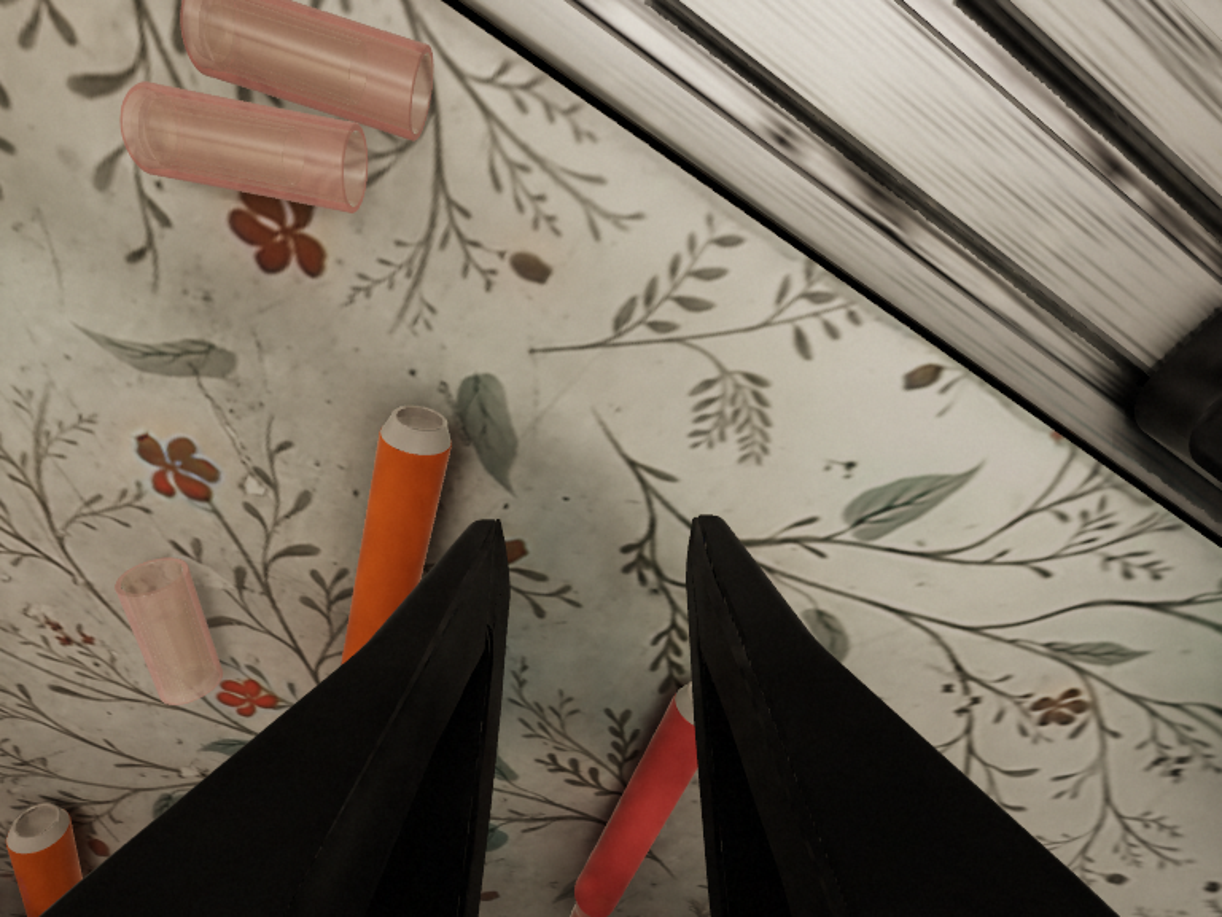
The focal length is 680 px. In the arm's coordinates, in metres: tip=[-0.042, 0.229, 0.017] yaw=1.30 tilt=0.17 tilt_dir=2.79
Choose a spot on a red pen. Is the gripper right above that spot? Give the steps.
Red pen: at (661, 777)
Spot straight below the gripper: (598, 401)
Error right in the image ≈ 0.017 m
Error up in the image ≈ -0.106 m
Image right, in the arm's axes = (cos(yaw), sin(yaw)) = (cos(1.30), sin(1.30)) = (0.267, 0.964)
Image up, in the arm's axes = (-sin(yaw), cos(yaw)) = (-0.964, 0.267)
Move = error right * image right + error up * image up = 0.017 * (0.267, 0.964) + (-0.106) * (-0.964, 0.267) = (0.107, -0.012) m
Target = tip + move = (-0.042, 0.229) + (0.107, -0.012) = (0.065, 0.217) m
Length of the move = sqrt(0.107^2 + (-0.012)^2) = 0.108 m
Lined up (within 0.02 m)? 0.108 >= 0.02, so no
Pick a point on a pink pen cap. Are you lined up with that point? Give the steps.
Pink pen cap: at (172, 651)
Spot straight below the gripper: (598, 401)
Error right in the image ≈ -0.103 m
Error up in the image ≈ -0.059 m
Image right, in the arm's axes = (cos(yaw), sin(yaw)) = (cos(1.30), sin(1.30)) = (0.267, 0.964)
Image up, in the arm's axes = (-sin(yaw), cos(yaw)) = (-0.964, 0.267)
Move = error right * image right + error up * image up = -0.103 * (0.267, 0.964) + (-0.059) * (-0.964, 0.267) = (0.029, -0.115) m
Target = tip + move = (-0.042, 0.229) + (0.029, -0.115) = (-0.013, 0.114) m
Length of the move = sqrt(0.029^2 + (-0.115)^2) = 0.119 m
Lined up (within 0.02 m)? 0.119 >= 0.02, so no
